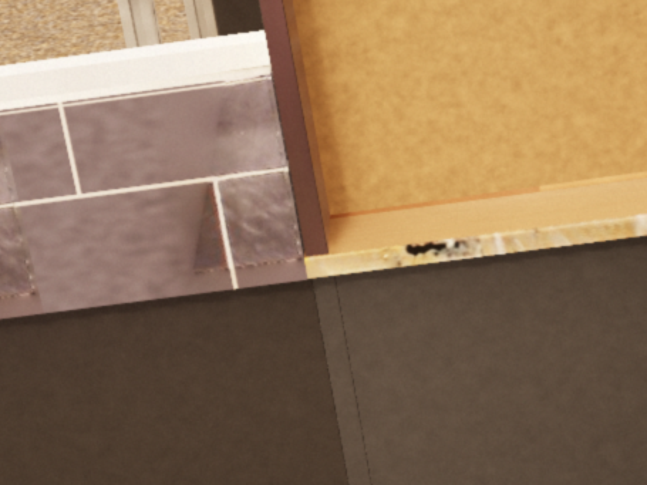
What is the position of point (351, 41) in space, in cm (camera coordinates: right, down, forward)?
(1.3, -9.4, 164.2)

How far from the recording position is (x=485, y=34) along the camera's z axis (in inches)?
64.58

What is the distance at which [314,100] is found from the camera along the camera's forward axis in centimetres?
165.6

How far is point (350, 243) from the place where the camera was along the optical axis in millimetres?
1656

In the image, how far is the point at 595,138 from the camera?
1666mm

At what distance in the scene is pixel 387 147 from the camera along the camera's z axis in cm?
166.8

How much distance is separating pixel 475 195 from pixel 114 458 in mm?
221

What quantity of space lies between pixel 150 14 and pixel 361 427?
0.49 metres

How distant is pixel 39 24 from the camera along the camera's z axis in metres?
3.26

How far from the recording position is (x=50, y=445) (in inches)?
67.50

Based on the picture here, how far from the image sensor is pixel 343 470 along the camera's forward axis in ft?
5.64

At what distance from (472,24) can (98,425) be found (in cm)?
27.2

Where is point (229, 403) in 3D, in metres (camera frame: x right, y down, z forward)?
(-0.046, 0.078, 1.701)

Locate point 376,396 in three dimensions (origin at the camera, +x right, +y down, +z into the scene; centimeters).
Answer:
(2.6, 7.5, 169.8)

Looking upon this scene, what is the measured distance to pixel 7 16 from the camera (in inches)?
129.35

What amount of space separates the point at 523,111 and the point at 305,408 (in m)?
0.18
